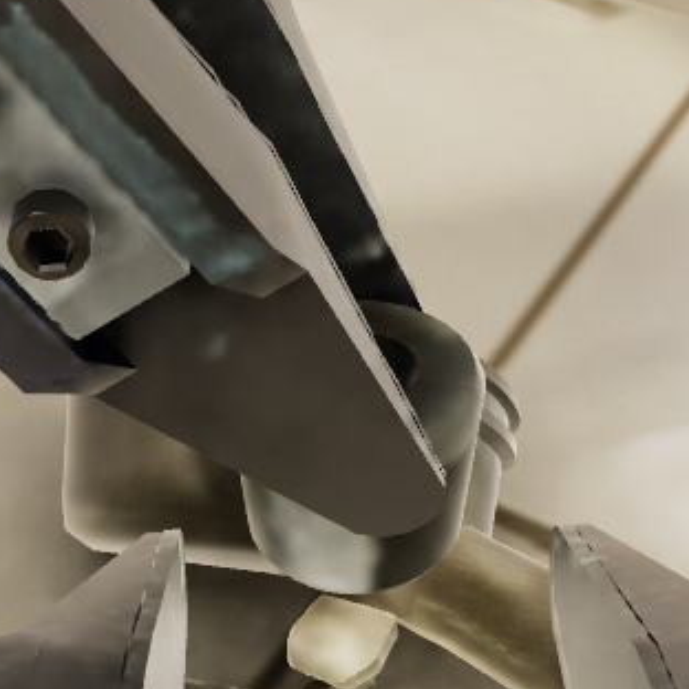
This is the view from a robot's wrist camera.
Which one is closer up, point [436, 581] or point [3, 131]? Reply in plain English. Should be point [3, 131].
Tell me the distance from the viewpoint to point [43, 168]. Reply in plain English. 11.8 cm or so.
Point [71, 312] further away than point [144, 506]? nope
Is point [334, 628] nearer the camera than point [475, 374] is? nope
